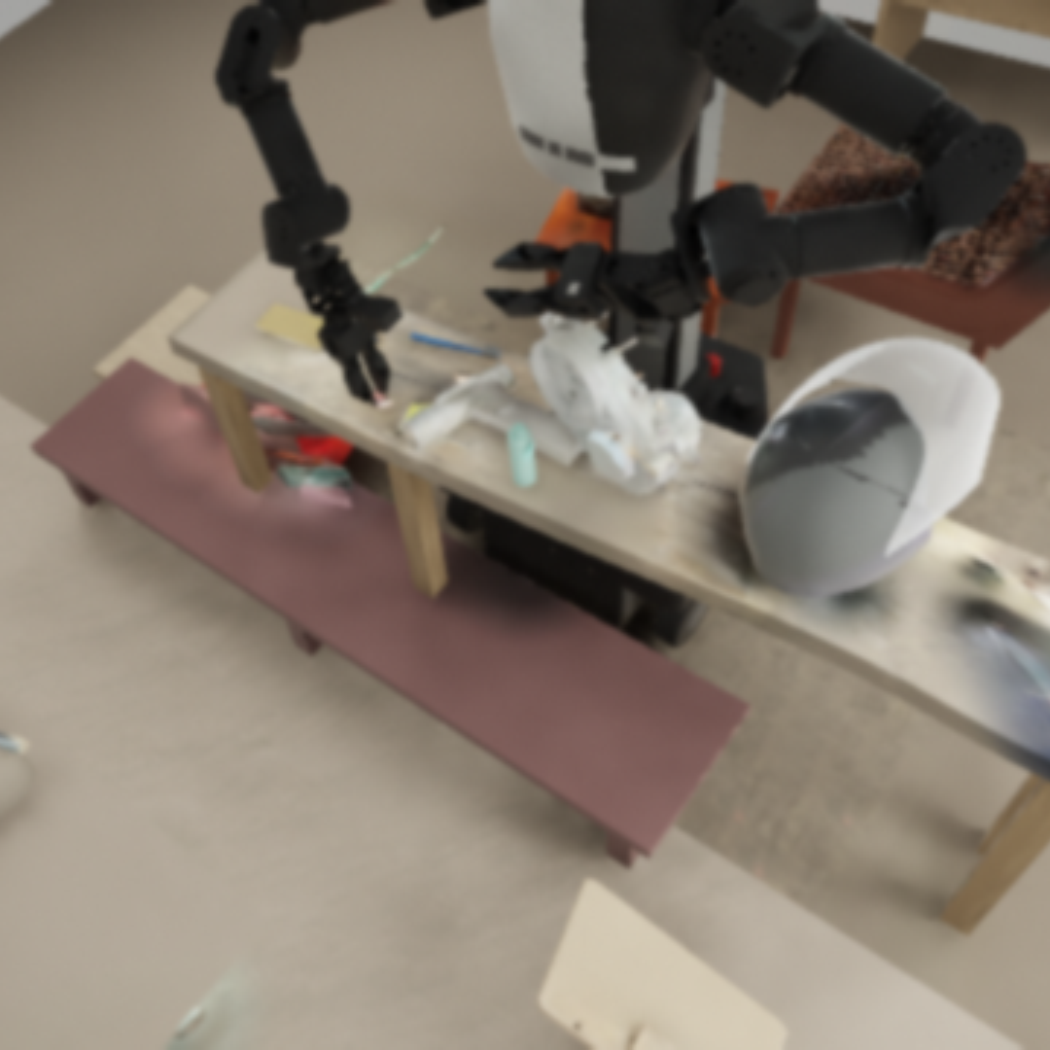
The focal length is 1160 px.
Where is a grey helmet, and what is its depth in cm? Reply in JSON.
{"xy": [864, 468], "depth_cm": 145.2}
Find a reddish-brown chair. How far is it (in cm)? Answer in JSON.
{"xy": [1022, 296], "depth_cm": 219.7}
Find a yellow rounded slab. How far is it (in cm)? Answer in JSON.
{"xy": [304, 328], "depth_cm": 210.0}
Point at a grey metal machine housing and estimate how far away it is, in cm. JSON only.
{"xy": [646, 453], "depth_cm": 166.5}
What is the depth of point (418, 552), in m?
2.176
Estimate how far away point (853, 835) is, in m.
2.086
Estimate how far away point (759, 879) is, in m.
2.067
